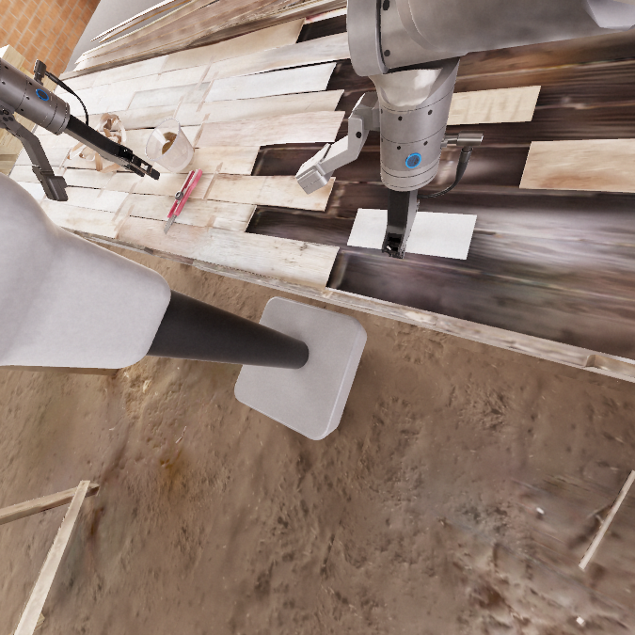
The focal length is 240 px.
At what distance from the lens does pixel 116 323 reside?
0.975 feet

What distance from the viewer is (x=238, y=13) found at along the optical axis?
680mm

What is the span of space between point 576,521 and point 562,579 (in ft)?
0.635

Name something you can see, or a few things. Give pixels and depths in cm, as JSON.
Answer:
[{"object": "loose veneer strip", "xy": [468, 113], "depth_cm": 41.5}, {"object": "stop bar", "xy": [408, 318], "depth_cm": 35.1}, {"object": "loose white veneer", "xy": [435, 238], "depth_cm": 38.0}, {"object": "wood veneer", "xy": [549, 159], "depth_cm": 35.6}]

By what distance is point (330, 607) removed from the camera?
0.972 m

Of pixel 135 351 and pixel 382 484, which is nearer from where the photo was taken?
pixel 135 351

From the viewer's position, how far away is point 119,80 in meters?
0.902

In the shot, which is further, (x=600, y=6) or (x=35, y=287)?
(x=35, y=287)

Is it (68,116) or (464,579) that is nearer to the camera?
(68,116)

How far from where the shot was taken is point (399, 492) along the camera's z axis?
0.999 m

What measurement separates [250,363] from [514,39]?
27.03 inches

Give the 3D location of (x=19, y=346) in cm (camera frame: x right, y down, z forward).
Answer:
(-29.1, 2.9, 22.6)

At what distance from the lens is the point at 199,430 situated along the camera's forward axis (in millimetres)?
1388

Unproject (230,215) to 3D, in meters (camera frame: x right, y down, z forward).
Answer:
(-0.196, -0.227, 0.537)

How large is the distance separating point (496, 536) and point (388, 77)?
1.350 meters

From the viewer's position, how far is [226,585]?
112.8 cm

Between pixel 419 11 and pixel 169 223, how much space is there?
646 mm

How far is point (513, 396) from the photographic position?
96.3 centimetres
